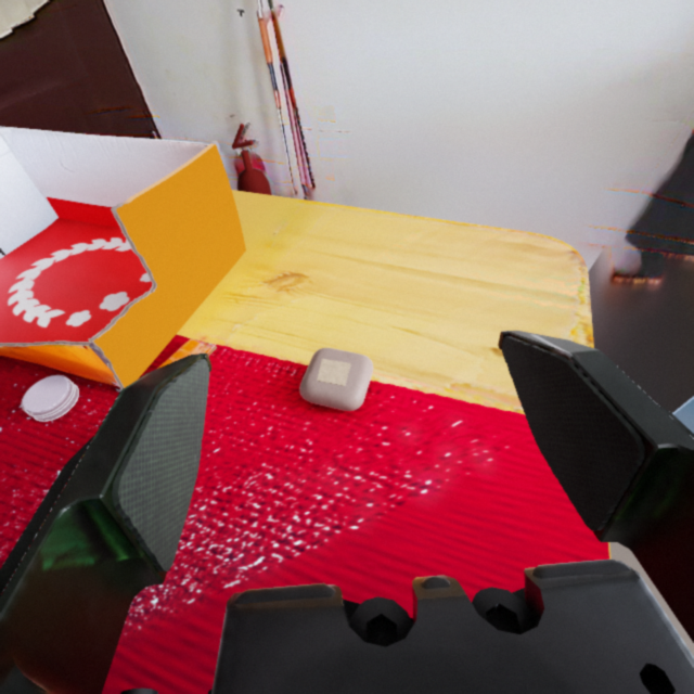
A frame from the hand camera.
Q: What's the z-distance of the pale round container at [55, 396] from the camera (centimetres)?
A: about 31 cm
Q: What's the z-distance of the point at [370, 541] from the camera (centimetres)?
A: about 24 cm
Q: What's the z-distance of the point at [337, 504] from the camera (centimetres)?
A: about 26 cm
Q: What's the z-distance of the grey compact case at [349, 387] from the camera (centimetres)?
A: about 29 cm
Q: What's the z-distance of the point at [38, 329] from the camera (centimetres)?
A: about 37 cm
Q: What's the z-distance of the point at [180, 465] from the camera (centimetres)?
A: about 8 cm
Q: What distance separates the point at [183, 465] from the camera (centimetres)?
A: about 9 cm
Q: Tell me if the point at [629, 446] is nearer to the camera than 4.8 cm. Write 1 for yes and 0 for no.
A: 0
